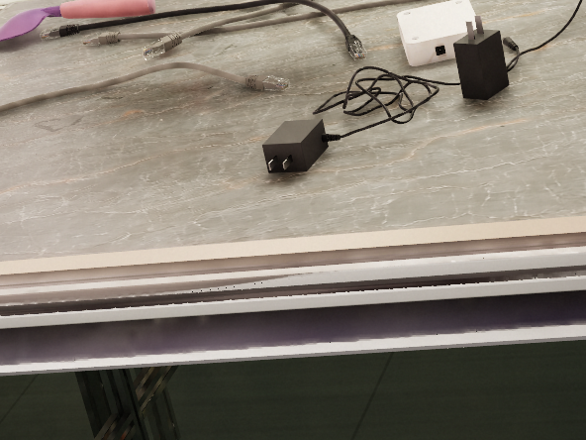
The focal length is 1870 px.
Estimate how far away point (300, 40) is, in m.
1.814
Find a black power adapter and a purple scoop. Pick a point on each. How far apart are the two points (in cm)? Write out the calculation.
Black power adapter: at (474, 57), depth ≈ 154.5 cm
Purple scoop: at (78, 11), depth ≈ 200.1 cm
Offset in the image plane ≈ 39.6 cm
Depth offset = 200.1 - 154.5 = 45.6 cm
Distance = √(offset in the image plane² + depth offset²) = √(39.6² + 45.6²) = 60.4 cm
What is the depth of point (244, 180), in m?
1.509
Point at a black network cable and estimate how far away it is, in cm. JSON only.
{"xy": [357, 46], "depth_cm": 172.3}
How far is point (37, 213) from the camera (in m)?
1.541
